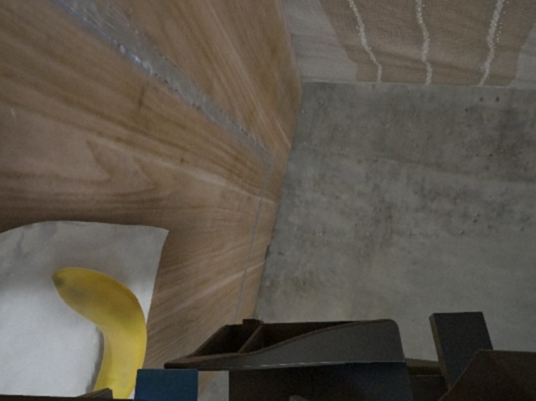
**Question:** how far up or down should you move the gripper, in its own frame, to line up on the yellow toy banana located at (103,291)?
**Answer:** Down: 1.2 centimeters.

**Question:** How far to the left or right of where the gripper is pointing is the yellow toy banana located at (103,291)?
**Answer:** Left: 7.3 centimeters.

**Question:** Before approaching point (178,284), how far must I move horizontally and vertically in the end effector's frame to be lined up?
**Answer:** Left: 4.7 centimeters and down: 12.4 centimeters.

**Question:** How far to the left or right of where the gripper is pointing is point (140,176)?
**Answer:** Left: 6.4 centimeters.

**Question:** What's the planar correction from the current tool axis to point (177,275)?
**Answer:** Left: 4.7 centimeters and down: 10.8 centimeters.

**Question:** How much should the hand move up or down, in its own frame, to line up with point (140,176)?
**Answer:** Up: 4.4 centimeters.

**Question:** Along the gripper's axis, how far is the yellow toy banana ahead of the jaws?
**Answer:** 9.7 centimeters.

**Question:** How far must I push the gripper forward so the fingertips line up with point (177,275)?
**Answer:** 26.8 centimeters.

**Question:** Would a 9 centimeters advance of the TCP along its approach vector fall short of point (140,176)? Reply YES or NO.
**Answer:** YES.

